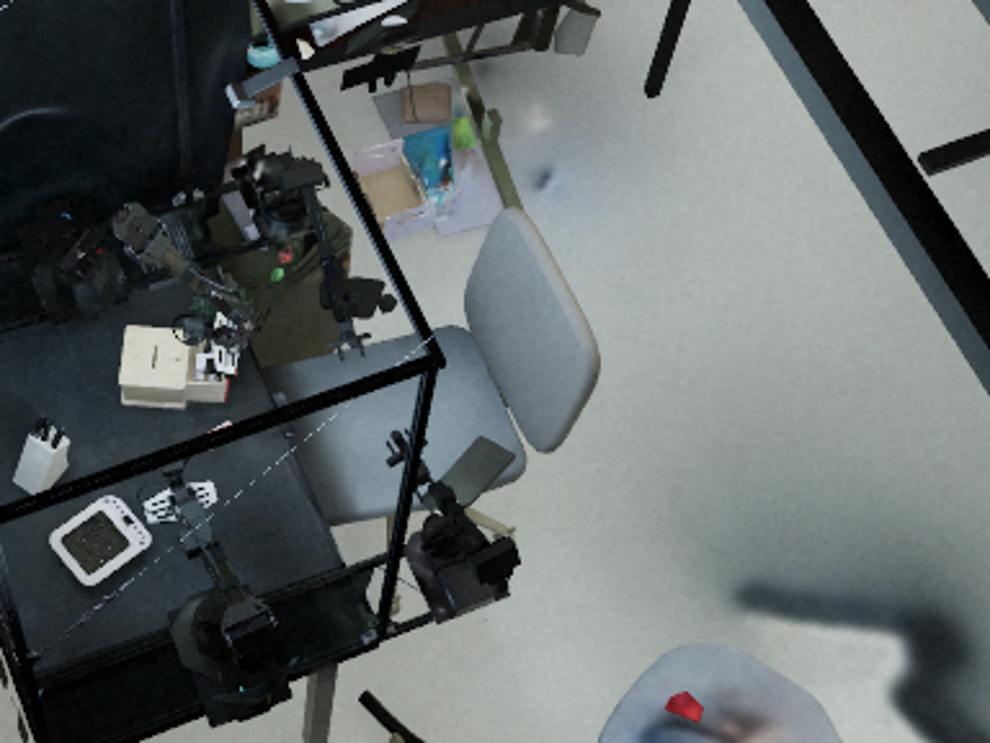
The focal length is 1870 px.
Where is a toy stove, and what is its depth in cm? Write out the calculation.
Pixel: (96, 550)
Opposite edges: (66, 564), (133, 515)
Size in pixels = sqrt((133 - 66)^2 + (564 - 515)^2) = 83 px
Real size ≈ 18.2 cm
Depth = focal length * real size / size in pixels = 1870 * 18.2 / 83 = 410.0 cm
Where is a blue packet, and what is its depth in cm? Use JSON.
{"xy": [429, 168], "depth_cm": 543.3}
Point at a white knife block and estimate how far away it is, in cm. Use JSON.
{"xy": [47, 470], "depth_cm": 409.3}
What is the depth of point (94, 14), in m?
3.825
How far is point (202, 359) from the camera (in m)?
4.226
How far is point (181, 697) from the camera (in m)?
3.967
